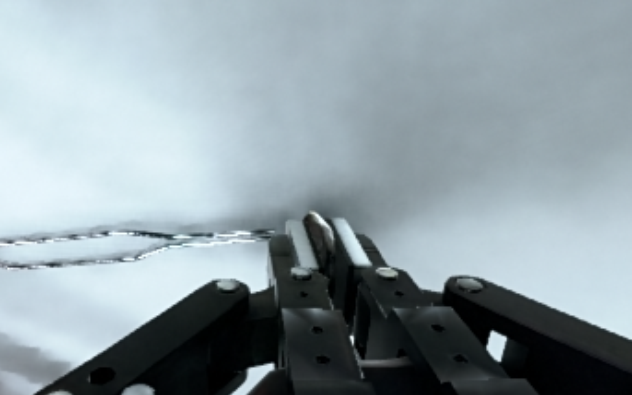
distance camera the surface at (494, 117)
about 0.164 meters
What's farther from the viewpoint: the surface at (319, 144) or the surface at (498, 235)?
the surface at (498, 235)
In terms of depth, which comes first from the camera: the surface at (623, 85) or the surface at (67, 333)?
the surface at (623, 85)
camera to the surface at (172, 124) distance pls
about 0.150 meters
How far away does the surface at (30, 157) sit from the point where this was shot?
about 0.149 meters
